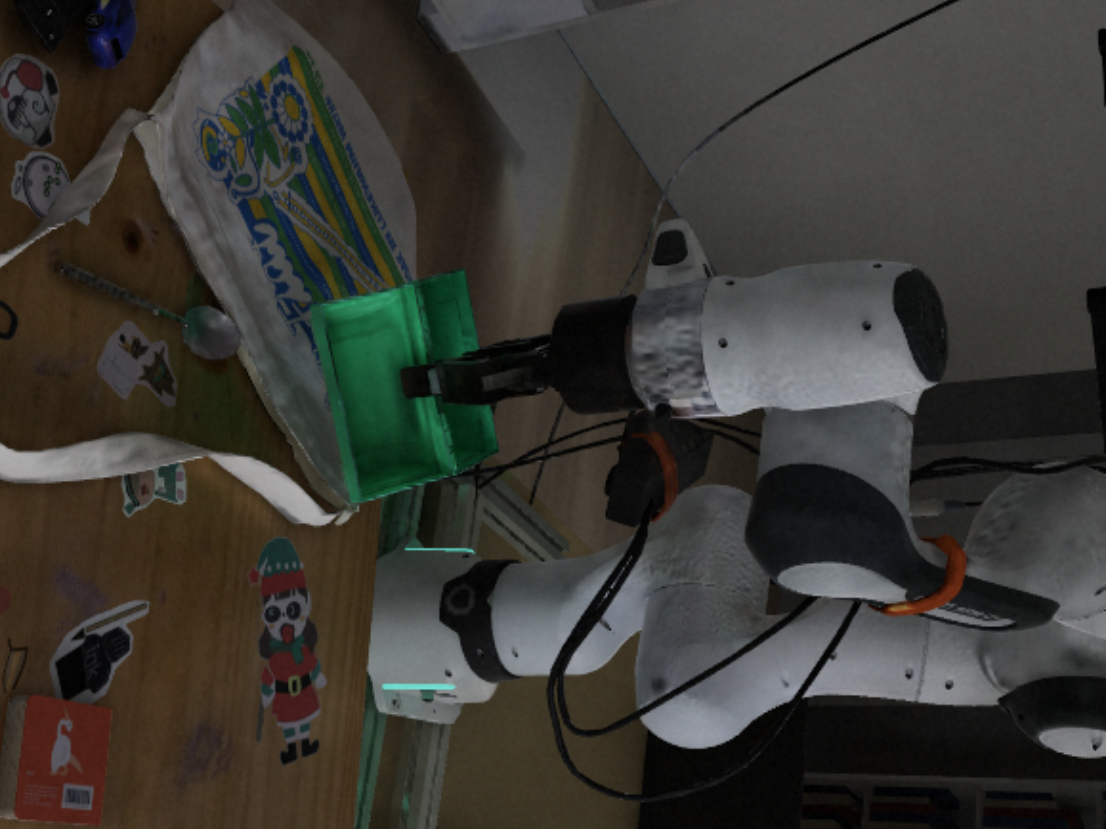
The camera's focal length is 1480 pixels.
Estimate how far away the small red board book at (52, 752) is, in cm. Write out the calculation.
True size ~ 6.9 cm
Endpoints: (45, 823), (58, 699)
Size in pixels = sqrt((58 - 45)**2 + (823 - 699)**2) = 125 px
Depth = focal length * true size / size in pixels = 1480 * 6.9 / 125 = 81.7 cm
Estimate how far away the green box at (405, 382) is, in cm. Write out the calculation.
True size ~ 13.9 cm
Endpoints: (386, 288), (427, 483)
Size in pixels = sqrt((427 - 386)**2 + (483 - 288)**2) = 199 px
Depth = focal length * true size / size in pixels = 1480 * 13.9 / 199 = 103.4 cm
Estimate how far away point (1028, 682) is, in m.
1.19
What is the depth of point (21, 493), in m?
0.84
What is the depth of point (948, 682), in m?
1.28
